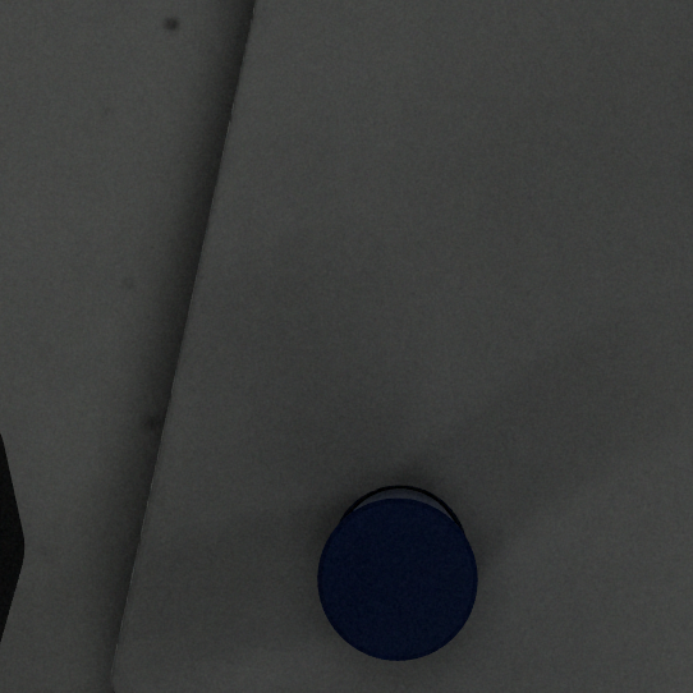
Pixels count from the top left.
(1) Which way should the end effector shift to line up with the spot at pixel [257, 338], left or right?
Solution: Left
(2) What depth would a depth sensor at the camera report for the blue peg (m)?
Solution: 0.14m
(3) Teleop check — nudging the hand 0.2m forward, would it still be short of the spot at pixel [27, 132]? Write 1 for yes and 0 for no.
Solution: 0
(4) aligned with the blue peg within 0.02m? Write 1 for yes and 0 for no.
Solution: 0
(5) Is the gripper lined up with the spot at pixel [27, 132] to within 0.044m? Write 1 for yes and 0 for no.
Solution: 0
